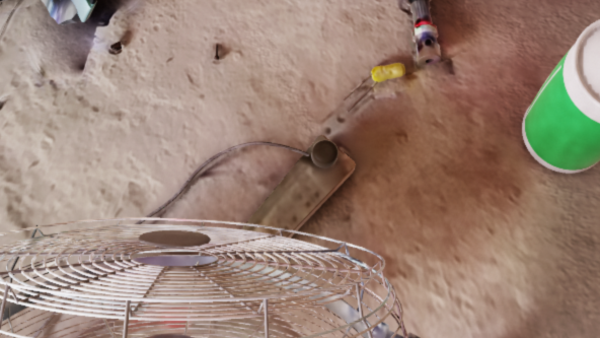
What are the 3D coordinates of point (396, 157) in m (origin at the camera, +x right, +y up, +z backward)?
(0.132, 0.015, -1.123)

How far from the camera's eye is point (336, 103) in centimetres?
114.6

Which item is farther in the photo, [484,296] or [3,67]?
[3,67]

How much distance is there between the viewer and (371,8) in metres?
1.193

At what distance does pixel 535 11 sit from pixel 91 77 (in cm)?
64.3

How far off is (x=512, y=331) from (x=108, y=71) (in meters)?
0.646

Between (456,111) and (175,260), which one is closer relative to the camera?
(175,260)

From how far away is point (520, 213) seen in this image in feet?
3.622

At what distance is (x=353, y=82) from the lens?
3.793 feet

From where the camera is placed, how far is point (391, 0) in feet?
3.932

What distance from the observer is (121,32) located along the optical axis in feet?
3.836

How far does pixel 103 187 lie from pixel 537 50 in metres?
0.638

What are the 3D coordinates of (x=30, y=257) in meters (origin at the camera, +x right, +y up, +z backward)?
(-0.349, -0.114, -1.066)

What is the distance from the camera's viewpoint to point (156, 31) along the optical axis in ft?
3.843

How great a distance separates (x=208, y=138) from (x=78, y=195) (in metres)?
0.188

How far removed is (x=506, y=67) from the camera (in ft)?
3.840
